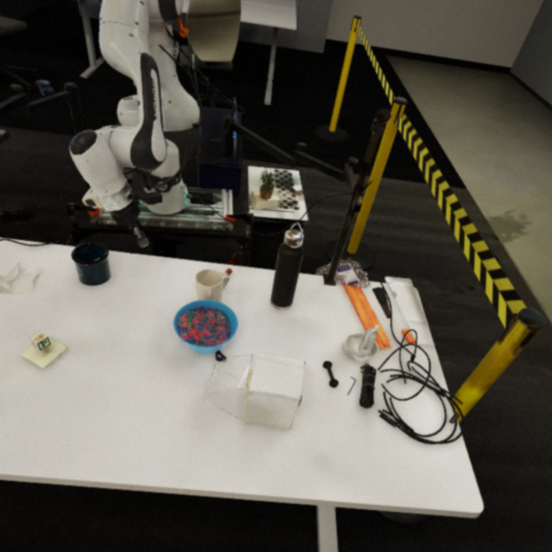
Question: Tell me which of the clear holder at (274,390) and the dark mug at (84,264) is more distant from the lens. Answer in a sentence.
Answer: Of the clear holder at (274,390) and the dark mug at (84,264), the one farther from the camera is the dark mug.

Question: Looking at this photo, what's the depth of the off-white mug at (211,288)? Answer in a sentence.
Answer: The depth of the off-white mug at (211,288) is 1.207 m.

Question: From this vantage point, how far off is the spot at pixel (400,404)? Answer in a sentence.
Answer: Along the camera's viewing axis, the spot at pixel (400,404) is 1.103 m out.

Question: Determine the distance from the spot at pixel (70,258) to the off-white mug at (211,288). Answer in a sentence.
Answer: A straight line from the spot at pixel (70,258) to the off-white mug at (211,288) would be 0.516 m long.

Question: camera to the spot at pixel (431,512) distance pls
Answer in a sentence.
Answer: The spot at pixel (431,512) sits 0.912 m from the camera.

